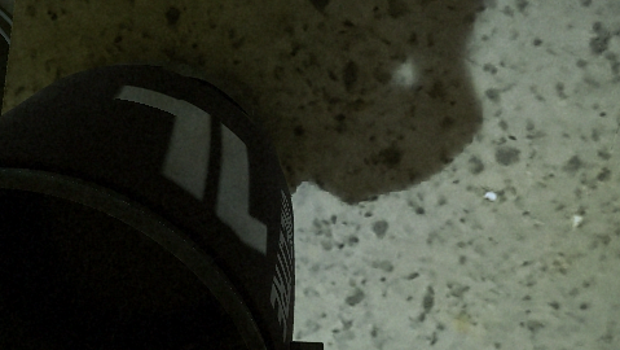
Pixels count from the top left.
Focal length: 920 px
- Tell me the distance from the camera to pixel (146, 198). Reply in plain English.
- The scene depth at pixel (146, 198) is 17.0 cm.
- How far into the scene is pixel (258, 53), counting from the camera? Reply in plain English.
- The estimated depth of pixel (258, 53) from the camera is 35.3 cm.
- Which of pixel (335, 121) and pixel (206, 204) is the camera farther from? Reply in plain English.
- From the camera's viewpoint, the farther of pixel (335, 121) and pixel (206, 204) is pixel (335, 121).
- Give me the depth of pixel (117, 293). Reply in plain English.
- Measured from the camera, pixel (117, 293) is 31.2 cm away.
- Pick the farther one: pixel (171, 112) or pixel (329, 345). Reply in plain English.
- Given pixel (171, 112) and pixel (329, 345), the farther one from the lens is pixel (329, 345).
